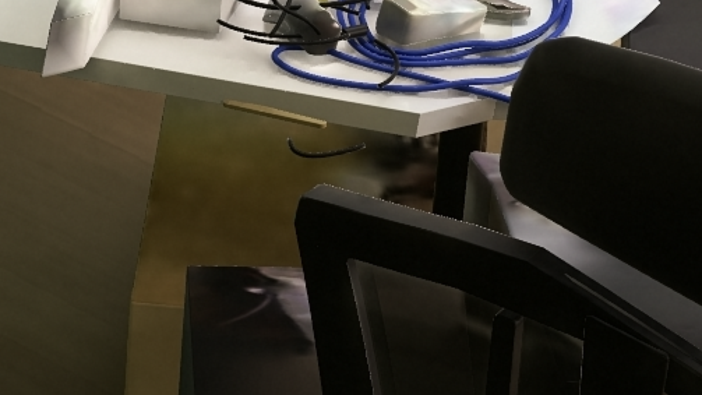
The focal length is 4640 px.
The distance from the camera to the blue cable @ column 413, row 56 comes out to 4.20 m.
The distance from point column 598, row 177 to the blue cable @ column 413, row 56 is 0.87 m.
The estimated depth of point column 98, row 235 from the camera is 5.30 m.
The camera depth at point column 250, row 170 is 4.62 m.
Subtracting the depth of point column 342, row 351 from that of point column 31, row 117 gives 2.00 m.
